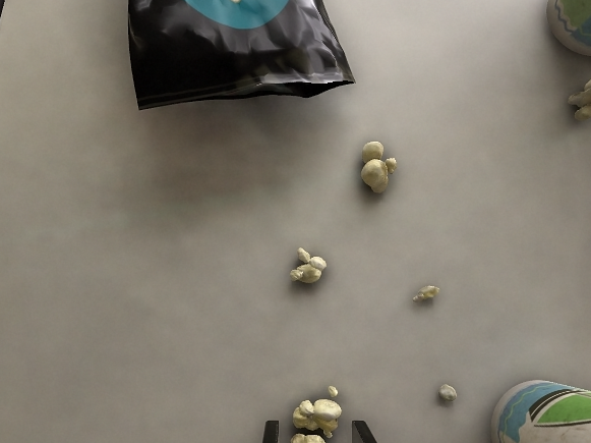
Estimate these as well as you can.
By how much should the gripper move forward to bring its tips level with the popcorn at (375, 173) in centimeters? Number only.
0.7

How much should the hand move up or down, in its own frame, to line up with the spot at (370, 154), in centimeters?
15.9 up

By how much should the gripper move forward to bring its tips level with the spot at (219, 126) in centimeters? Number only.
2.0

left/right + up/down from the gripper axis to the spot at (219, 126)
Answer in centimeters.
5.8 left, then 18.2 up

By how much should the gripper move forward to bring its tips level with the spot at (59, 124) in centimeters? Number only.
2.0

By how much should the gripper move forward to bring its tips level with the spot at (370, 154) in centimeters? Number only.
1.1

